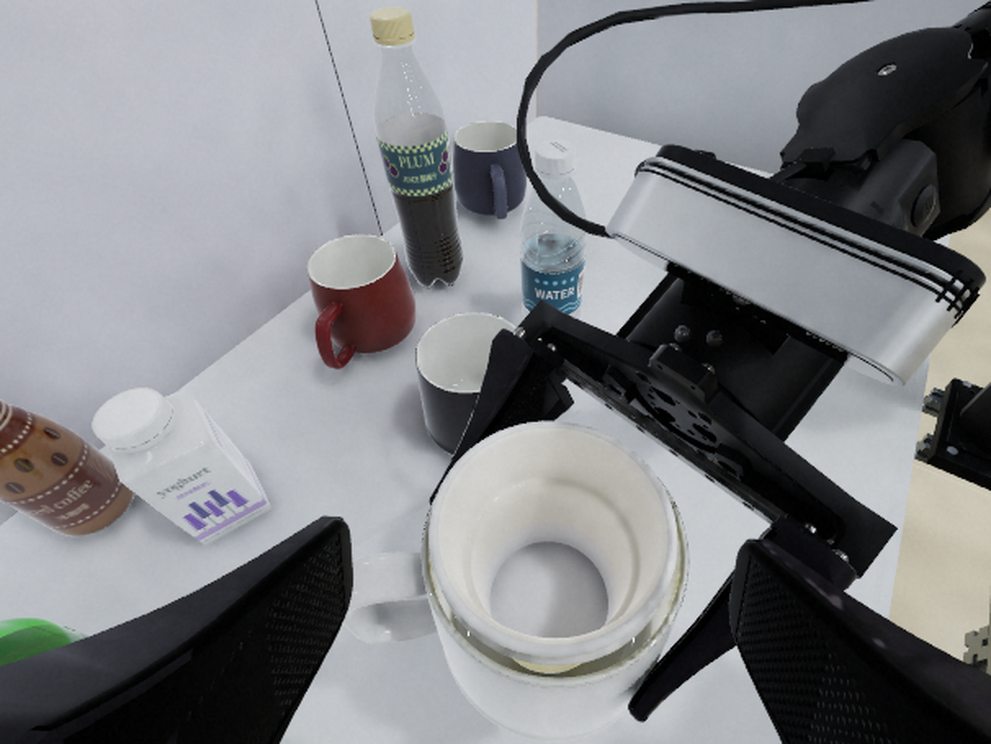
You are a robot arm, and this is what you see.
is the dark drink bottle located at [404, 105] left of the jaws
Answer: yes
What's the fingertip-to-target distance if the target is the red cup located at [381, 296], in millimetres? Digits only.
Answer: 376
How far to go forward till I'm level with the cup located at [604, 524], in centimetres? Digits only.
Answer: 6.9
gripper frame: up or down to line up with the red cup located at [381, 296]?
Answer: up
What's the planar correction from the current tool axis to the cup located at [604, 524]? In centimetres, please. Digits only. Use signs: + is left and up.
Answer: -2.4, -3.1
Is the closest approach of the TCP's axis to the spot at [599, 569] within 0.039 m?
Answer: no
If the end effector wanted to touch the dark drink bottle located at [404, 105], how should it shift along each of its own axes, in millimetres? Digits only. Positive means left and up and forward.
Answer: 113, 175, 350
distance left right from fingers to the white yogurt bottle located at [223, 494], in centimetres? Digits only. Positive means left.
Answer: 22.3
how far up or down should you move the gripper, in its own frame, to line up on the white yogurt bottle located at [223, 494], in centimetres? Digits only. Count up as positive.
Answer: -9.9
